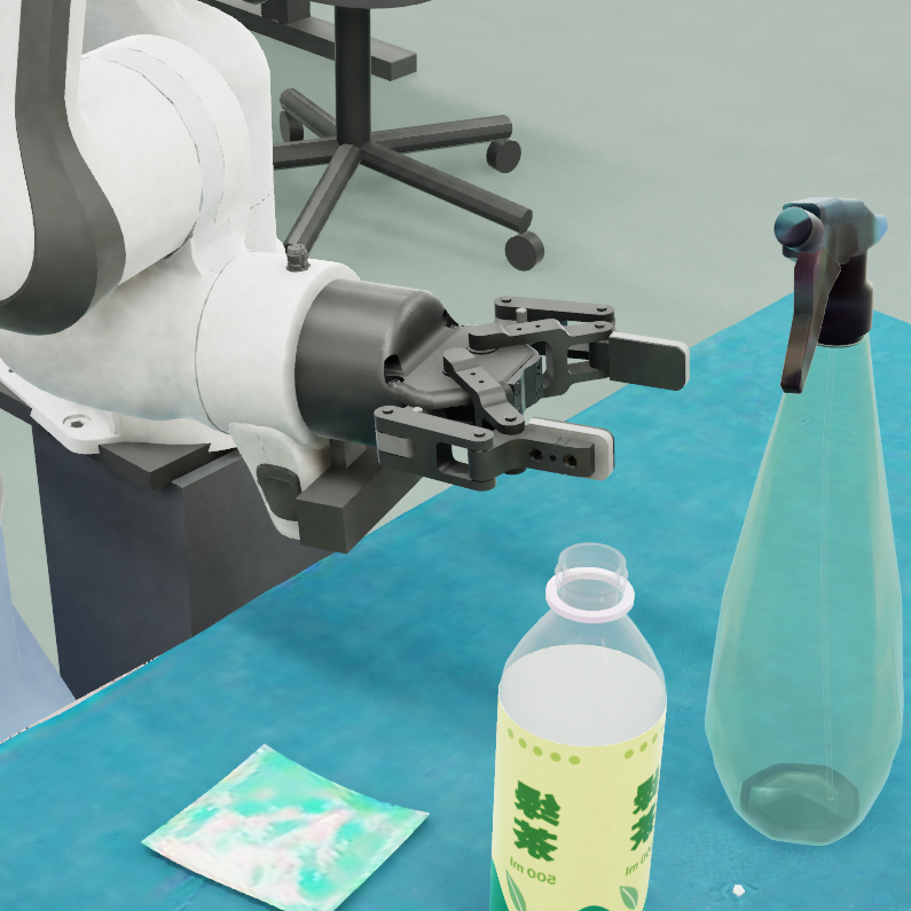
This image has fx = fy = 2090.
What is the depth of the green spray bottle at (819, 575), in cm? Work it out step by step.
True size ≈ 29.5 cm
Edge pixels: (790, 842), (861, 200)
Size in pixels = √((861 - 790)² + (842 - 200)²) = 646 px
Depth = focal length · true size / size in pixels = 2090 · 29.5 / 646 = 95.4 cm
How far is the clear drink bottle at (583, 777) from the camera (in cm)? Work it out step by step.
True size ≈ 6.6 cm
Edge pixels: (495, 772), (658, 782)
Size in pixels = √((658 - 495)² + (782 - 772)²) = 163 px
Depth = focal length · true size / size in pixels = 2090 · 6.6 / 163 = 84.6 cm
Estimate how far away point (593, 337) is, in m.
0.97
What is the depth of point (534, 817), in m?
0.83
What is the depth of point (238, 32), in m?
1.16
